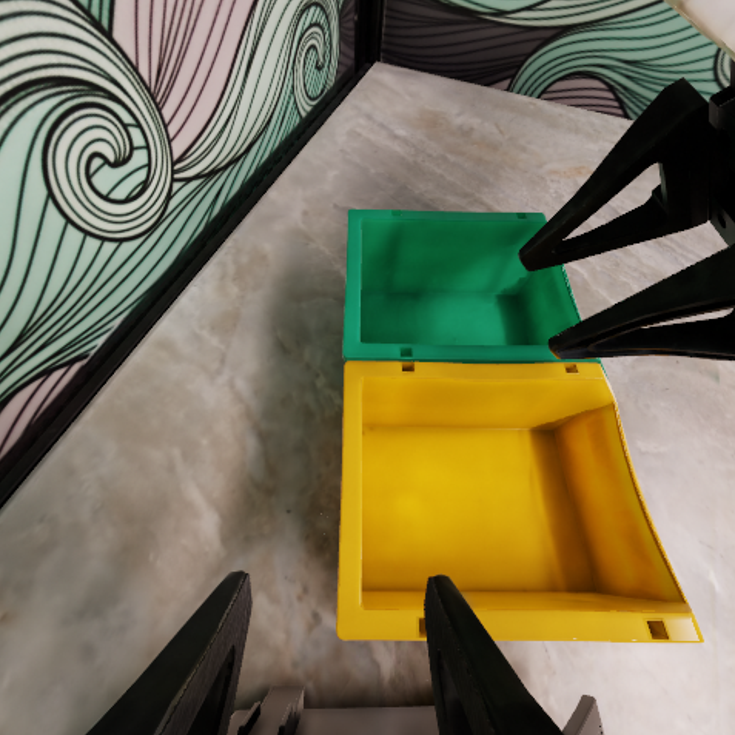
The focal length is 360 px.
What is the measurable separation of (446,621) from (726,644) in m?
0.253

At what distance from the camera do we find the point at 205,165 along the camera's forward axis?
344mm

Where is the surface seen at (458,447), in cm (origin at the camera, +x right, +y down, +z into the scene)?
(6.1, 5.4, 25.3)

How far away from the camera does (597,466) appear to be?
8.75 inches

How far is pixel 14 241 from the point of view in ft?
0.717

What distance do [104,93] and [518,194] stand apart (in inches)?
14.70

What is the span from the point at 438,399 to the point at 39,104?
29.5 centimetres

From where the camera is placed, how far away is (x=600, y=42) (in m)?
0.471

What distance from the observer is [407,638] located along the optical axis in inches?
5.52

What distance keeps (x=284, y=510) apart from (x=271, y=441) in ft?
0.151

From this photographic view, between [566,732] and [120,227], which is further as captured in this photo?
[120,227]

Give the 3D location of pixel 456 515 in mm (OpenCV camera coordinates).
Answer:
(55, 92, 233)

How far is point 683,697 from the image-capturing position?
20.3 centimetres

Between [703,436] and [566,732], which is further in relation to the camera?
[703,436]

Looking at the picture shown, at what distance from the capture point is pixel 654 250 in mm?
360

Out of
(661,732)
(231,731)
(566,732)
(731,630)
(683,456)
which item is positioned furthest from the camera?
(683,456)

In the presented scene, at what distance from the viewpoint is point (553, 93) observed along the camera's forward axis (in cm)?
53.1

